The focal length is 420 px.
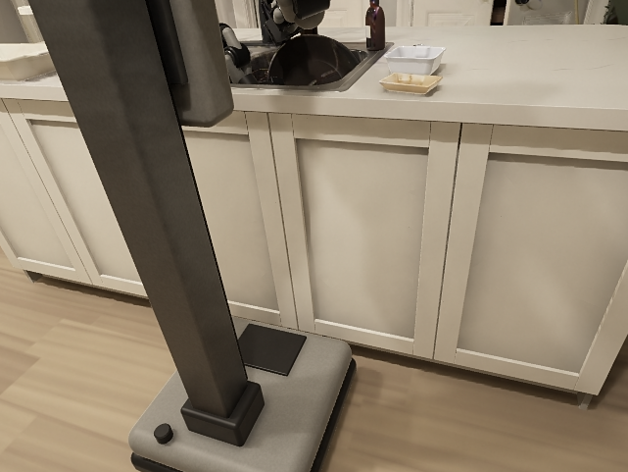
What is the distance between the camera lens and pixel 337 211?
111.7 cm

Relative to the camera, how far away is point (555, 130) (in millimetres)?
811

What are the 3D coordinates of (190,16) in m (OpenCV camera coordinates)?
(-0.181, -0.323, 0.631)

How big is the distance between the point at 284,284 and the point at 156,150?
74.9cm

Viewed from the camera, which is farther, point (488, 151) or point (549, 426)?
point (549, 426)

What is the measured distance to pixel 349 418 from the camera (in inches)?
49.77

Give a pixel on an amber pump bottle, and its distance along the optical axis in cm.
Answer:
(375, 44), 124.0 cm

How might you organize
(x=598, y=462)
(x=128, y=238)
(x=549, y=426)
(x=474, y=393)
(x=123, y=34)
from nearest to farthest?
(x=123, y=34), (x=128, y=238), (x=598, y=462), (x=549, y=426), (x=474, y=393)

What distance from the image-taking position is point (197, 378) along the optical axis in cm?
92.8

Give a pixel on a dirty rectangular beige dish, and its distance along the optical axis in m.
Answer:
(410, 81), 0.934 m

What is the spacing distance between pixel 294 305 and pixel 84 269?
0.894 meters

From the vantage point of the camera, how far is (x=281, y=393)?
1.126 m

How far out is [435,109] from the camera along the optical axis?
845 millimetres

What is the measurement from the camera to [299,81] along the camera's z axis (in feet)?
4.378

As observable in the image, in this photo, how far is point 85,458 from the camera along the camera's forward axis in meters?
1.236

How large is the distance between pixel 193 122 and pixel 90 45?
0.200 meters

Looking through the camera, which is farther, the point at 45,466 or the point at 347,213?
the point at 45,466

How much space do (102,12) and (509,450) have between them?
1323mm

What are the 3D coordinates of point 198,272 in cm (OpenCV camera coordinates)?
(-21.4, 6.7, 79.2)
